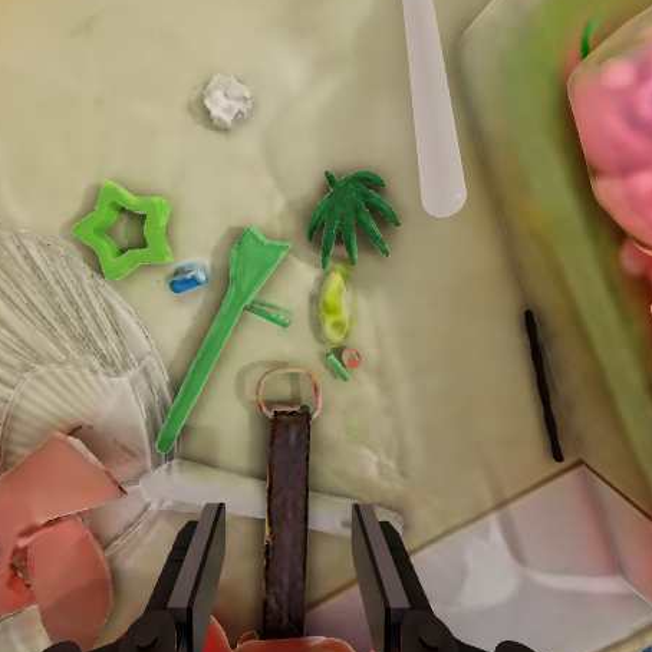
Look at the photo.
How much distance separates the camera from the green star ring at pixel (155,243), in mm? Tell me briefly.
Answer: The green star ring at pixel (155,243) sits about 130 millimeters away.
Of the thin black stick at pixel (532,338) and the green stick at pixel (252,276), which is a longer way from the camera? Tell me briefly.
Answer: My answer is the thin black stick.
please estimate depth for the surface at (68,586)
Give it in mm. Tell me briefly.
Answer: That's 163 millimeters.
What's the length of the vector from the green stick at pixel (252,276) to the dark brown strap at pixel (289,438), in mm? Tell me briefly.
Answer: approx 83 millimeters
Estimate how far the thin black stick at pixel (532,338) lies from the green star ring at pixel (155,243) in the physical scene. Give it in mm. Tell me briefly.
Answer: Around 193 millimeters, point to point.
